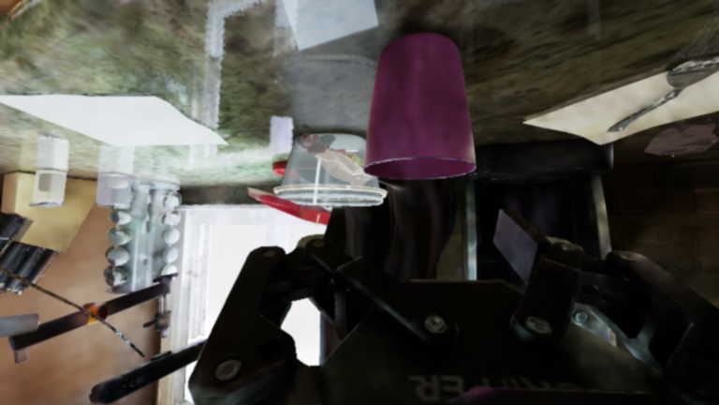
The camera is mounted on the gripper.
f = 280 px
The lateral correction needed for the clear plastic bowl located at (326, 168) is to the left.
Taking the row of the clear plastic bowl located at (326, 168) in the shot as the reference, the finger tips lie below it.
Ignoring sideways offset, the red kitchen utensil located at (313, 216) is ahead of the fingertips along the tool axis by 0.138 meters.
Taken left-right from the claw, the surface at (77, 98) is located 0.323 meters to the left.
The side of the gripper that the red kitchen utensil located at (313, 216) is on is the left.
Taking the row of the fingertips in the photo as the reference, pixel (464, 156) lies above it.
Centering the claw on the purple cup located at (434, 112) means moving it 0.009 meters to the right and 0.057 meters up.
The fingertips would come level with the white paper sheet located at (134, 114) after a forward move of 0.174 meters.
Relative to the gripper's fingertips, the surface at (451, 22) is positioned 0.021 meters to the right, 0.106 meters up and 0.047 meters forward.
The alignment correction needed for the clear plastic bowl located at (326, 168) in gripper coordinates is 0.081 meters to the left and 0.027 meters down.
